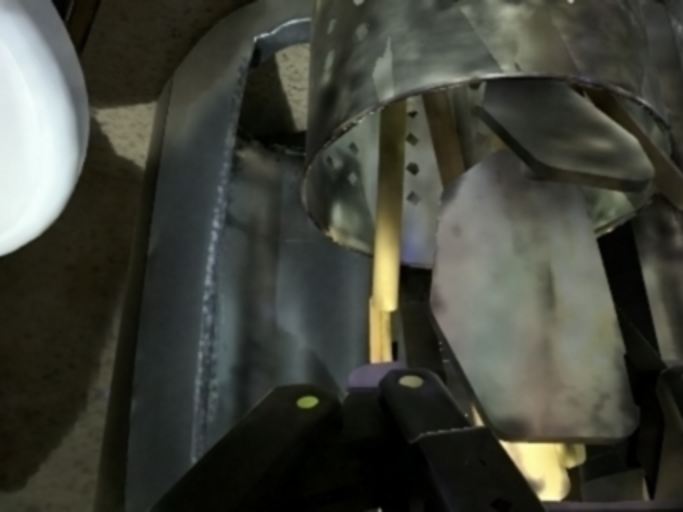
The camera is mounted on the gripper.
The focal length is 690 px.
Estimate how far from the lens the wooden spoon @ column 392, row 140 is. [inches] 10.3 inches
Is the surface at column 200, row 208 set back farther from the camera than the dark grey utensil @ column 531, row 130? yes
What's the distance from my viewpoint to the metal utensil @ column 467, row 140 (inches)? 10.5 inches
